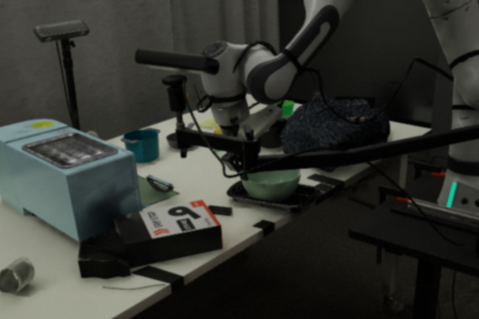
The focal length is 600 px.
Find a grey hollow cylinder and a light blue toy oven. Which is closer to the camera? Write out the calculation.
Grey hollow cylinder: pixel (27, 270), depth ~ 129.0 cm
Light blue toy oven: pixel (109, 182), depth ~ 144.5 cm
Comparison: 129.0 < 144.5
Answer: grey hollow cylinder
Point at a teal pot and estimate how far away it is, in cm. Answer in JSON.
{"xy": [147, 136], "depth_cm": 202.3}
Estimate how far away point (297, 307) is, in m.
2.55
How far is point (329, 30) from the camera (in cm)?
132.7
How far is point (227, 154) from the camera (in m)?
1.49
